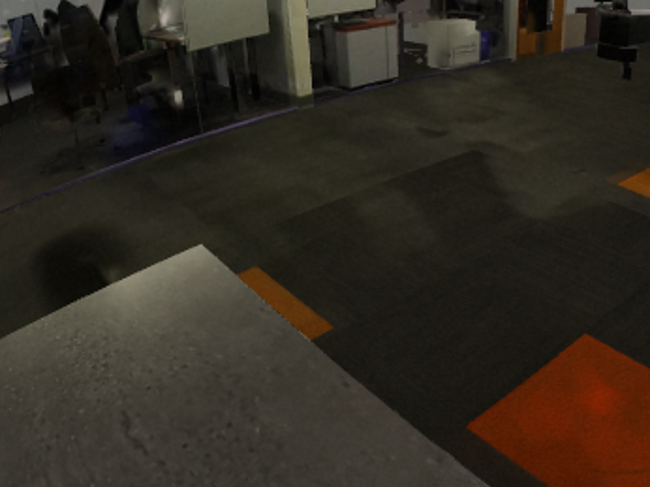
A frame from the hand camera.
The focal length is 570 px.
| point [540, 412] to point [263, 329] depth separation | 107.8 cm. |
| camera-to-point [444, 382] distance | 170.5 cm. |
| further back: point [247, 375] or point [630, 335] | Point [630, 335]. |
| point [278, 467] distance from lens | 32.9 cm. |
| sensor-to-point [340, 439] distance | 34.3 cm. |
